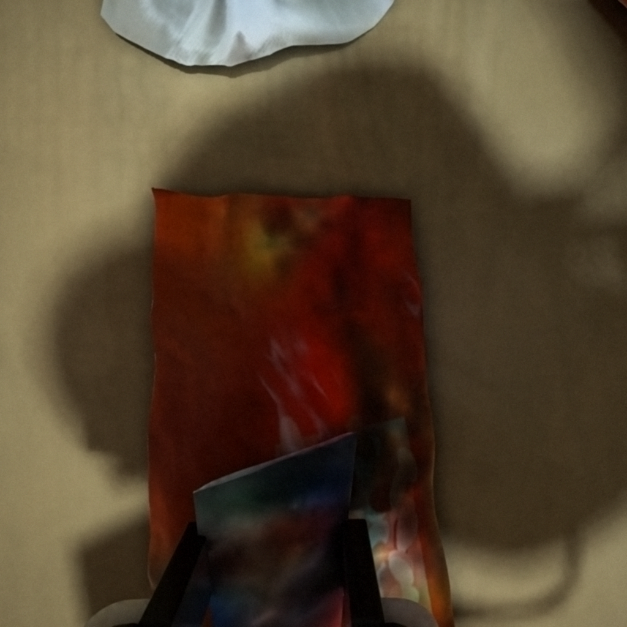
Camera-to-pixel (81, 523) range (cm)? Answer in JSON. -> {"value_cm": 18.7}
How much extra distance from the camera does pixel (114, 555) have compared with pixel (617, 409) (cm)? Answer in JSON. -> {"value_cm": 2.6}
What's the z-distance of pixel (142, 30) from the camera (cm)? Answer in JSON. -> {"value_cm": 15.9}
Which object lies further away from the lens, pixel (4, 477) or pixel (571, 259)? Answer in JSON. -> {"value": "pixel (4, 477)"}
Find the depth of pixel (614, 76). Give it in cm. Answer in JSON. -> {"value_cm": 15.1}
